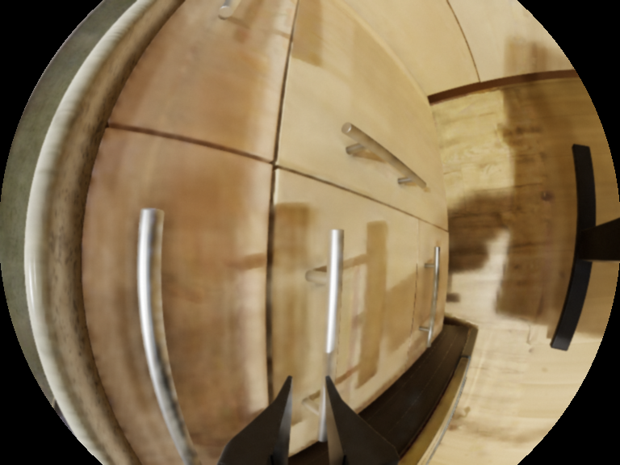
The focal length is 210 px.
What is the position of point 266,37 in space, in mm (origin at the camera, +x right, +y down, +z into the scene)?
(-44, -197, 150)

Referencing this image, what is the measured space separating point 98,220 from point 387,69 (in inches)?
20.42

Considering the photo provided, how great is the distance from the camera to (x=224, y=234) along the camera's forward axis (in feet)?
0.424

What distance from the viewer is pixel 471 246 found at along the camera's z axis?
1.912 feet

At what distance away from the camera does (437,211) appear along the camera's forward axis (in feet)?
1.531

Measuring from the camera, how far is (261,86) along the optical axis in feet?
0.487

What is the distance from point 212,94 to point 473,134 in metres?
0.849

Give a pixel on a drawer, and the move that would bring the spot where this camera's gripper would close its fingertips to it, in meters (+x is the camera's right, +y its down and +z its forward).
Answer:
[157,369], offset (-0.069, -0.039, -0.054)

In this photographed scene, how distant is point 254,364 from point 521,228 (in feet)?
2.581

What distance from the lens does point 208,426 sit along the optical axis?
10.1cm

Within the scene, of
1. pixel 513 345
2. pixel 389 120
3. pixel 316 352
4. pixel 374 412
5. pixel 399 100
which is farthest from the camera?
pixel 513 345

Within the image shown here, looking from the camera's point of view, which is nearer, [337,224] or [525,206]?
[337,224]

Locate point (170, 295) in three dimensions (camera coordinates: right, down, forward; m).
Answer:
(-0.081, 0.037, 0.103)

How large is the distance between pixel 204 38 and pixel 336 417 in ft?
0.893

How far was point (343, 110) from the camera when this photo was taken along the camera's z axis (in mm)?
222

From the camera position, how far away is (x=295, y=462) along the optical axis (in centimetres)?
14.2

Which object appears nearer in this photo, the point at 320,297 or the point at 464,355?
the point at 320,297

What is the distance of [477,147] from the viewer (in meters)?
0.563
